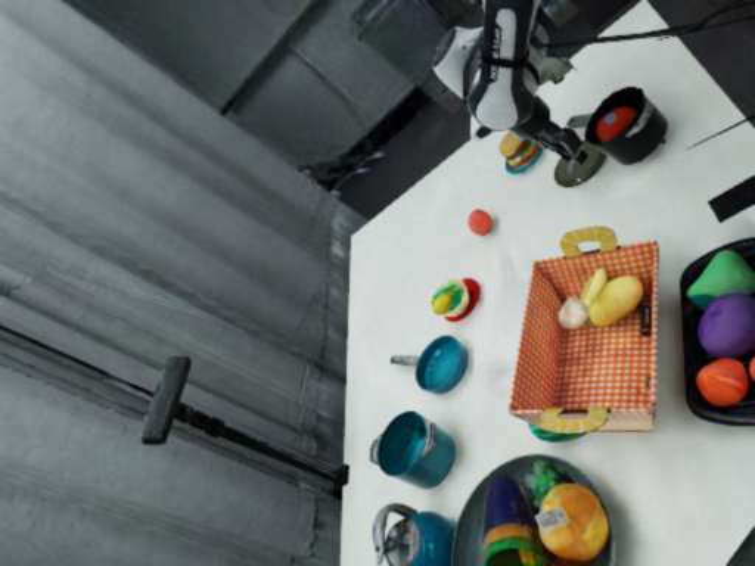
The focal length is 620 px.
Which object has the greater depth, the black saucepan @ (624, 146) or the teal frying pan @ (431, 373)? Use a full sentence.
For the black saucepan @ (624, 146) versus the teal frying pan @ (431, 373), the deeper object is the teal frying pan.
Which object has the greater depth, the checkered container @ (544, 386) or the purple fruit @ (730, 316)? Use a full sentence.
For the checkered container @ (544, 386) versus the purple fruit @ (730, 316), the deeper object is the checkered container.
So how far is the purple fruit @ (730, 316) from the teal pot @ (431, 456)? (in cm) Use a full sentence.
From the purple fruit @ (730, 316) to the teal pot @ (431, 456) it is 48.6 cm.
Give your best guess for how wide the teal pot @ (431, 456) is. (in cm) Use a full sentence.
The span of the teal pot @ (431, 456) from edge to edge is 13.4 cm.
